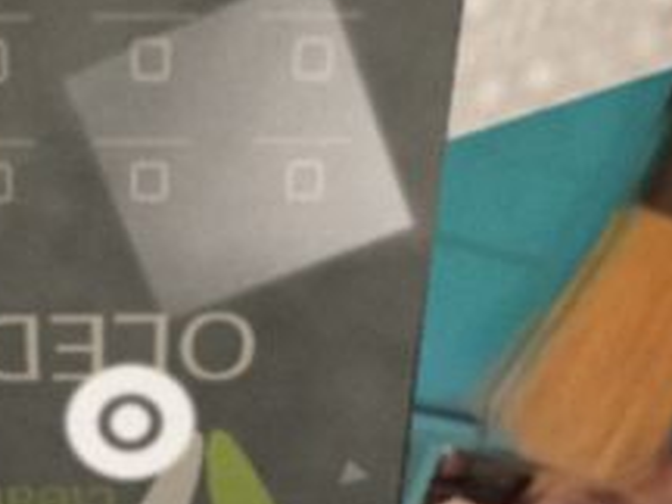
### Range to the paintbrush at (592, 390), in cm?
That's 23.2 cm.

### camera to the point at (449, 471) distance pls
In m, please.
That's 0.241 m.

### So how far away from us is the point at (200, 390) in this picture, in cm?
The point at (200, 390) sits about 13.5 cm away.

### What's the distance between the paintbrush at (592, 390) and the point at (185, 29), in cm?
14.4 cm or so.

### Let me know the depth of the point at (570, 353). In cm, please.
Close to 22.9 cm.

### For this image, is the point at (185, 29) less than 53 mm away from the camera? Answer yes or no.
no

